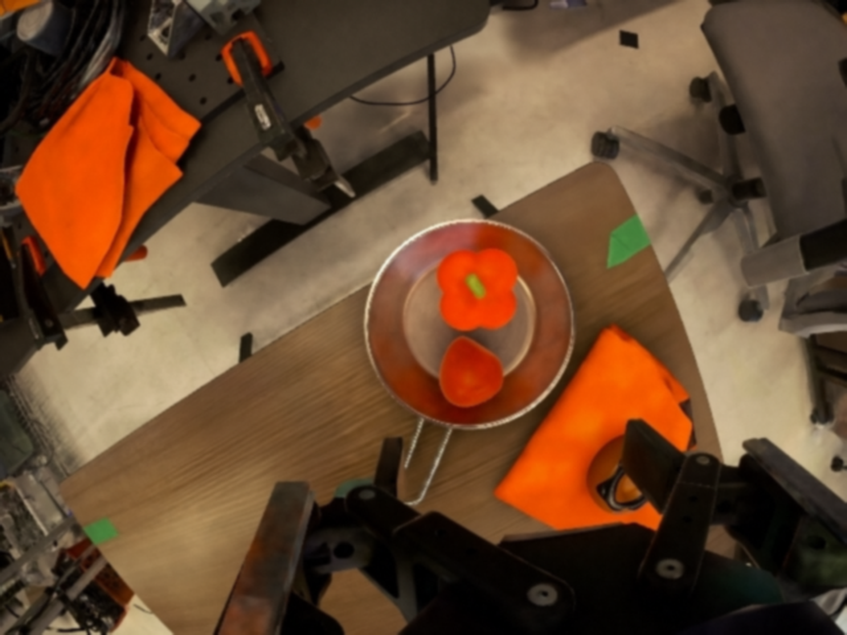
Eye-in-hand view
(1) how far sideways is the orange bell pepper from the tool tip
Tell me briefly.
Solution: Just about 1.0 centimetres to the left.
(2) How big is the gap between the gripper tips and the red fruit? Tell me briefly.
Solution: Close to 9.1 centimetres.
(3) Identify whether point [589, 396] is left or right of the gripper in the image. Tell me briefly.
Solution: Right, I think.
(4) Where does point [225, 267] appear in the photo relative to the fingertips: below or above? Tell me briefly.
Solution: Point [225, 267] appears above the fingertips in the photo.
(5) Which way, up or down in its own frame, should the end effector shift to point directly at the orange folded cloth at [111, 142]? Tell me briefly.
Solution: It's up in the gripper's frame.
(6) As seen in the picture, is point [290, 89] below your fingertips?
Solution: No.
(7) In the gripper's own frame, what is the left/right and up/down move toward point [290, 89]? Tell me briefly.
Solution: Move 13.3 centimetres to the left and 19.5 centimetres up.
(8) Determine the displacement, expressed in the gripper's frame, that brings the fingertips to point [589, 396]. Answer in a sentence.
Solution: Move 7.8 centimetres to the right, 2.3 centimetres down and 11.2 centimetres forward.
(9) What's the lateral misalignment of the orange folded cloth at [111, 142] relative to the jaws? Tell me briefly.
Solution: Around 27.5 centimetres to the left.
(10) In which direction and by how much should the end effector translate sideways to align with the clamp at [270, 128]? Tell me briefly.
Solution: I'd say 12.8 centimetres to the left.
